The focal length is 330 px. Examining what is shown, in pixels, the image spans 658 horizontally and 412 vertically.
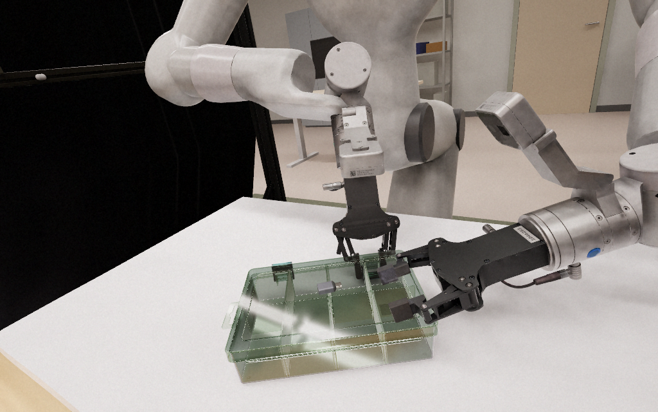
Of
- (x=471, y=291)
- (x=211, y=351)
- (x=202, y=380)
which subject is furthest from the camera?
(x=211, y=351)

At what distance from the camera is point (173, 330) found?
403mm

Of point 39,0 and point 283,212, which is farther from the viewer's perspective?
point 39,0

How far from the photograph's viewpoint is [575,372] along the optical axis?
0.944 feet

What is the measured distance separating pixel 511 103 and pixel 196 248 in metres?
0.540

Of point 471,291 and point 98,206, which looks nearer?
point 471,291

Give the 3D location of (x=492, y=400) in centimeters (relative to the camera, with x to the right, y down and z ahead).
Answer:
(13.7, 16.3, 27.4)

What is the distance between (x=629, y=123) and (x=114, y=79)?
149.8 cm

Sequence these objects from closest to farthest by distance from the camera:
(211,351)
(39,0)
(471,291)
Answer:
(471,291) → (211,351) → (39,0)

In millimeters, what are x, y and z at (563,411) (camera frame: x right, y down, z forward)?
(186, 162, 259)

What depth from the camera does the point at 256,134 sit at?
175.3cm

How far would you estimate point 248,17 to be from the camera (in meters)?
1.542

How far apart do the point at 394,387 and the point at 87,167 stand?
1348mm

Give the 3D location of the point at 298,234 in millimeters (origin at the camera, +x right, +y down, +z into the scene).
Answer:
(-56, 52, 598)

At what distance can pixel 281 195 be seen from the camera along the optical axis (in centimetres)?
190.2

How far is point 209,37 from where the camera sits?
0.569 metres

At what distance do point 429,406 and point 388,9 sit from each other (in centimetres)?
47.8

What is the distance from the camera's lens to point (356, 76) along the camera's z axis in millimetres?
403

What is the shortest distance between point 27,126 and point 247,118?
0.971 m

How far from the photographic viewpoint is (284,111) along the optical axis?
0.470 metres

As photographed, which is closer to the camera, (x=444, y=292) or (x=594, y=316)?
(x=444, y=292)

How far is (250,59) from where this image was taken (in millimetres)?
470

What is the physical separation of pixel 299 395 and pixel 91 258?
1.402m
